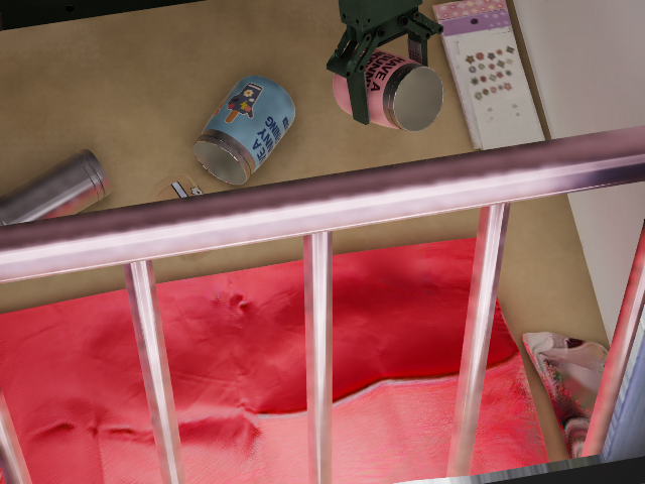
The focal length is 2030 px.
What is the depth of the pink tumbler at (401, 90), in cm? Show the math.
Actual size ≈ 8.2 cm
Edge pixels: (391, 127), (411, 59)
Size in pixels = √((411 − 391)² + (127 − 59)²) = 71 px
Depth = focal length × actual size ÷ size in pixels = 2030 × 8.2 ÷ 71 = 234.5 cm
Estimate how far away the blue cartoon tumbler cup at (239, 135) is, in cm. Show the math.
Actual size ≈ 13.7 cm
Edge pixels: (211, 173), (278, 84)
Size in pixels = √((278 − 211)² + (173 − 84)²) = 111 px
Depth = focal length × actual size ÷ size in pixels = 2030 × 13.7 ÷ 111 = 250.5 cm
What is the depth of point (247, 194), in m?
1.426
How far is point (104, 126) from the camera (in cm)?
252.8
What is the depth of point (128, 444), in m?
2.283
